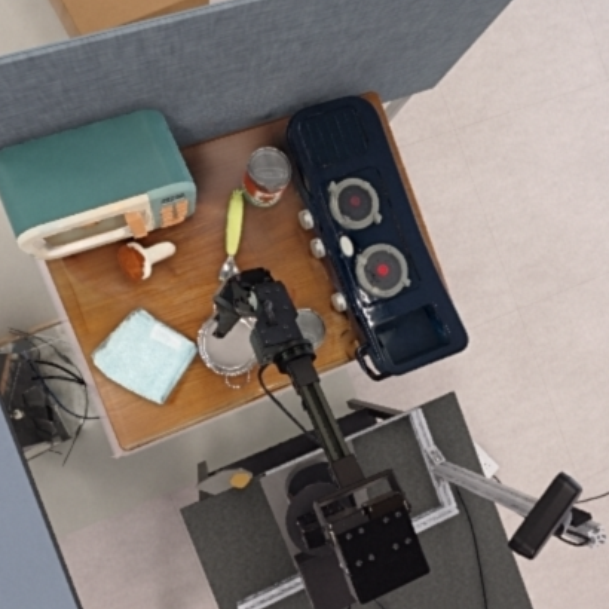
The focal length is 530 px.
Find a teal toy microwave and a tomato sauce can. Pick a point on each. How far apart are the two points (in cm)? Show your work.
Teal toy microwave: at (110, 178), depth ~ 65.8 cm
Tomato sauce can: at (260, 186), depth ~ 76.6 cm
Difference across the image ~ 18.0 cm
Depth difference = 76.6 - 65.8 = 10.8 cm
Straight-line distance = sqrt(difference across the image**2 + depth difference**2) = sqrt(18.0**2 + 10.8**2) = 21.0 cm
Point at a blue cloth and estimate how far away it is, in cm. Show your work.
Position in the image: (137, 366)
Edges: (111, 333), (179, 378)
Apparent span = sqrt((179 - 111)**2 + (378 - 333)**2) = 82 px
True span ~ 12.0 cm
Depth = focal length * true span / apparent span = 530 * 12.0 / 82 = 77.6 cm
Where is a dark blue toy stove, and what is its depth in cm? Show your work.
Position in the image: (372, 235)
Edges: (314, 104), (420, 368)
Apparent span = sqrt((420 - 314)**2 + (368 - 104)**2) = 284 px
True span ~ 44.4 cm
Depth = focal length * true span / apparent span = 530 * 44.4 / 284 = 82.9 cm
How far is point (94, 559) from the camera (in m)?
1.425
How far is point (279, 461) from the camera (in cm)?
135.1
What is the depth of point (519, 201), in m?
1.698
